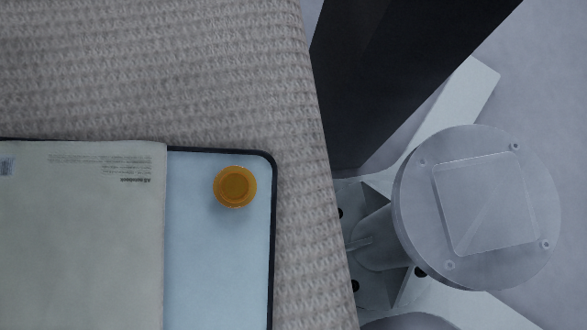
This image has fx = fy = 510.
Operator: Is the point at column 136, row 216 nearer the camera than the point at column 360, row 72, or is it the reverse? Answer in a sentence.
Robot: It's the point at column 136, row 216.
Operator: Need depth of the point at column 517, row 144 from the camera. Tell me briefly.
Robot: 635 millimetres.
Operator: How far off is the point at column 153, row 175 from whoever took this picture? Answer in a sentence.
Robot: I'd say 348 millimetres.
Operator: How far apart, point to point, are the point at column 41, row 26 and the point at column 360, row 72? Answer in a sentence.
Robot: I'd say 354 millimetres.
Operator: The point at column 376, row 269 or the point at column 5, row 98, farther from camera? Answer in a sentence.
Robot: The point at column 376, row 269 lies farther out.
